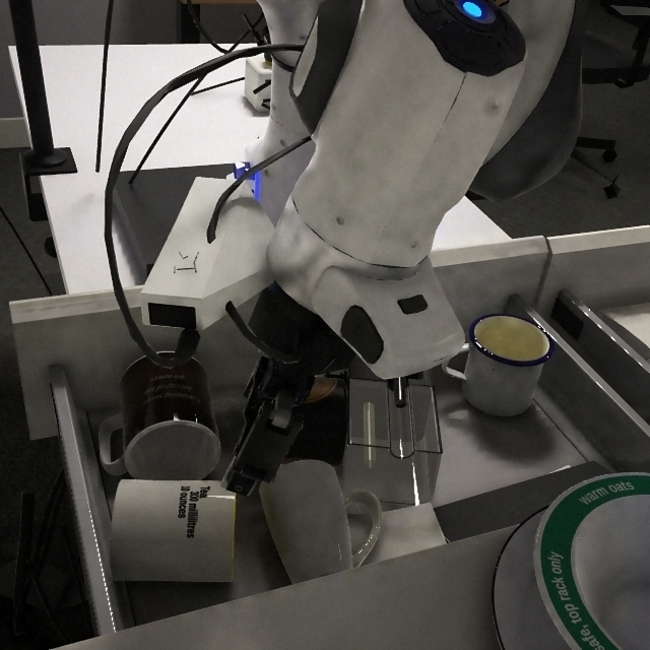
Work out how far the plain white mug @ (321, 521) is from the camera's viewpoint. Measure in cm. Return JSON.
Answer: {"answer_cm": 67.1}
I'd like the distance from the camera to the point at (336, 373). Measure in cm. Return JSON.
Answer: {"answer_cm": 93.0}
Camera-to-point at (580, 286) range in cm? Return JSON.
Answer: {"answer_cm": 100.6}
